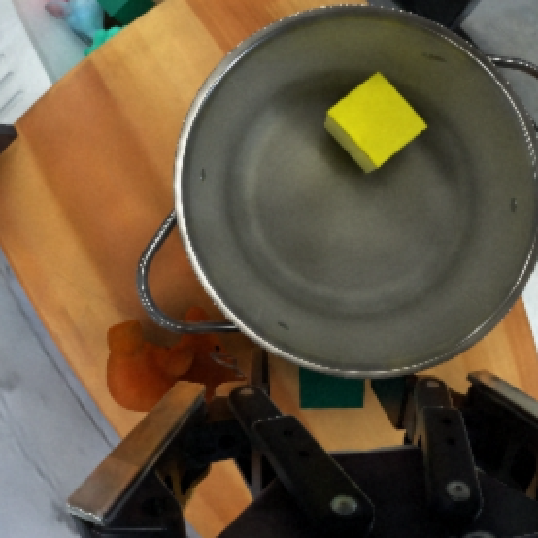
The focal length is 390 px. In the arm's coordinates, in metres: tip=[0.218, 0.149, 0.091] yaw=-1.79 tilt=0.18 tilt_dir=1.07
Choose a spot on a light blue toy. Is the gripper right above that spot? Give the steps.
Light blue toy: pixel (90, 12)
Spot straight below the gripper: (318, 341)
Offset right in the image ≈ -0.178 m
Offset up in the image ≈ 0.241 m
Image right, in the arm's axes = (cos(yaw), sin(yaw)) = (cos(-1.79), sin(-1.79)) = (-0.217, -0.976)
Image up, in the arm's axes = (-sin(yaw), cos(yaw)) = (0.976, -0.217)
Move = offset right × image right + offset up × image up = -0.178 × (-0.217, -0.976) + 0.241 × (0.976, -0.217) = (0.274, 0.121) m
Goal = tip + move = (0.218, 0.149) + (0.274, 0.121) = (0.492, 0.270) m
Distance to move = √(0.274² + 0.121²) = 0.300 m
Lined up (within 0.02 m)? 0.300 ≥ 0.02, so no
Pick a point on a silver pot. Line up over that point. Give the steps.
Silver pot: pixel (263, 142)
Spot straight below the gripper: (318, 341)
Offset right in the image ≈ -0.028 m
Offset up in the image ≈ 0.096 m
Image right, in the arm's axes = (cos(yaw), sin(yaw)) = (cos(-1.79), sin(-1.79)) = (-0.217, -0.976)
Image up, in the arm's axes = (-sin(yaw), cos(yaw)) = (0.976, -0.217)
Move = offset right × image right + offset up × image up = -0.028 × (-0.217, -0.976) + 0.096 × (0.976, -0.217) = (0.100, 0.006) m
Goal = tip + move = (0.218, 0.149) + (0.100, 0.006) = (0.318, 0.155) m
Distance to move = √(0.100² + 0.006²) = 0.100 m
Already lined up (within 0.02 m)? 0.100 ≥ 0.02, so no
